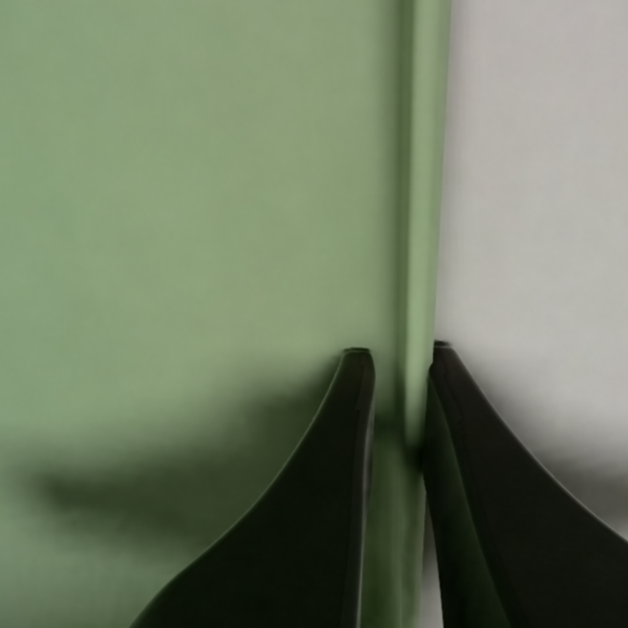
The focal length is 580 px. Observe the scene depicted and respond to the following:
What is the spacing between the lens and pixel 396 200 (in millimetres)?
94

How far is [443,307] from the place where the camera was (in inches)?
4.28

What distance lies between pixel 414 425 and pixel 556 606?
0.184ft

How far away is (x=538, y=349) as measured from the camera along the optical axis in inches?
4.35

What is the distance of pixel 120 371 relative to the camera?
12.5 cm

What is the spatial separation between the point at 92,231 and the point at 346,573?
0.077 metres

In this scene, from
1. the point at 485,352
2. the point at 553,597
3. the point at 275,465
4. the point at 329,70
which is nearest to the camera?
the point at 553,597

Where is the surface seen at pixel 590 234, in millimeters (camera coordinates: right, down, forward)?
(48, -14, 97)

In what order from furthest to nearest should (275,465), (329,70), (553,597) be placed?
(275,465), (329,70), (553,597)

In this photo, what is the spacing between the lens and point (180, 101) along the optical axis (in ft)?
0.309

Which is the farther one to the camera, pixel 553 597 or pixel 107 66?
pixel 107 66

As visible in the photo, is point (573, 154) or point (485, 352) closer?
point (573, 154)

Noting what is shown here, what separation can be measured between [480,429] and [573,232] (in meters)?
0.040

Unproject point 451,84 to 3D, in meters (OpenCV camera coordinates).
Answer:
(0.021, -0.035, 0.089)

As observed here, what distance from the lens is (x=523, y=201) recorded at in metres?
0.096

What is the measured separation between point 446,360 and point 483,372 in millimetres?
18

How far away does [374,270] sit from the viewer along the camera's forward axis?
104mm

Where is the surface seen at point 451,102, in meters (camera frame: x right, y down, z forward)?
(0.022, -0.033, 0.090)

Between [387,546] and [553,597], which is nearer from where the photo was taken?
[553,597]

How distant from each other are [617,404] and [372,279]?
5.9 centimetres

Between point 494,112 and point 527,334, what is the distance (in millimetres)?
43

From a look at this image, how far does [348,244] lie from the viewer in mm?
102

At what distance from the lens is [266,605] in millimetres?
53
